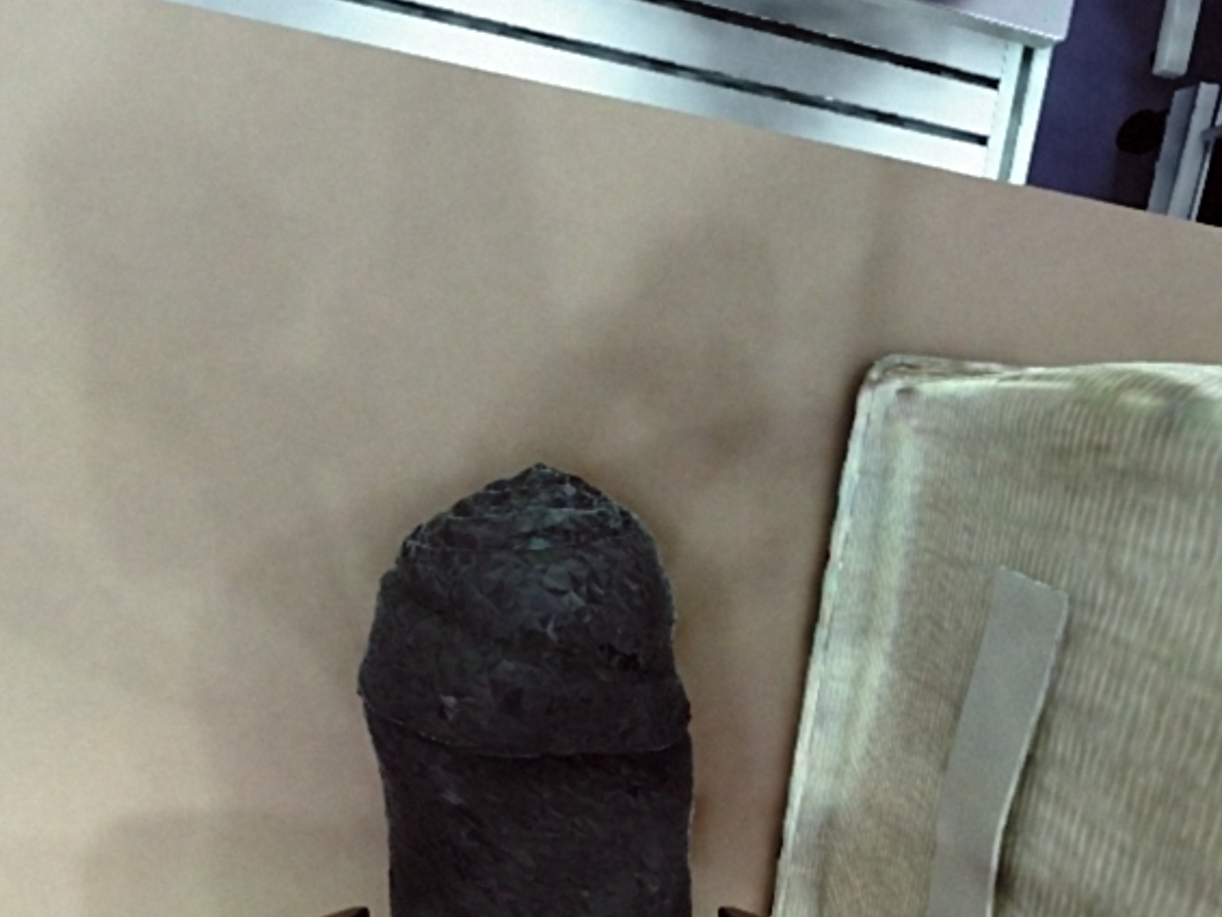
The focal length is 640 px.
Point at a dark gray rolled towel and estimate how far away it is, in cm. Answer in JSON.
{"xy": [589, 790], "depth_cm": 13.6}
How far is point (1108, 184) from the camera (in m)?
1.249
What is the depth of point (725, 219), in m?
0.192
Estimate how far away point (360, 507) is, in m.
0.184
